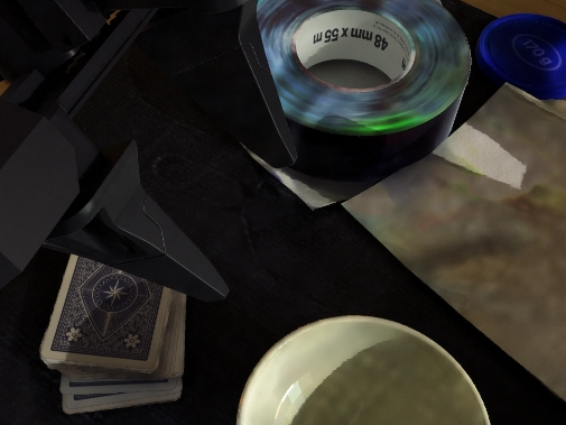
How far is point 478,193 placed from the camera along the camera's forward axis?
0.506 m

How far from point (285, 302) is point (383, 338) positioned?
8.6 centimetres

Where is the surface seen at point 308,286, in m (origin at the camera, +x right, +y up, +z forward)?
(0.015, -0.044, 0.467)

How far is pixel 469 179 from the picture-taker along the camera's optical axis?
0.511 m

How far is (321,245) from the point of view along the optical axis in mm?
485

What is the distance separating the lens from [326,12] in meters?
0.536

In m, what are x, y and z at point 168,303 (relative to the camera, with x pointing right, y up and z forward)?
(-0.065, -0.051, 0.443)

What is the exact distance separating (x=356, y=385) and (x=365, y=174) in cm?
15.0

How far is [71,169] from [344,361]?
9.63 inches

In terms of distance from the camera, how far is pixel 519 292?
46.5 centimetres

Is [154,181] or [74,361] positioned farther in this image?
[154,181]

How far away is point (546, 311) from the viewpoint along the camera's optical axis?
45.8 cm

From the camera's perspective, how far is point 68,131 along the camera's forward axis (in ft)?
0.663

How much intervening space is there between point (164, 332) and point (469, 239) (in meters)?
0.195

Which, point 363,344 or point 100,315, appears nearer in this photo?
point 363,344

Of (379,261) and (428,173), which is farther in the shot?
(428,173)

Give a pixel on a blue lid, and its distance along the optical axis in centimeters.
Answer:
(541, 73), 56.6 centimeters

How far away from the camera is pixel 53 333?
0.428m

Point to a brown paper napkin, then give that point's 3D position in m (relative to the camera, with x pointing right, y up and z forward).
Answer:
(517, 171), at (0.152, 0.027, 0.515)
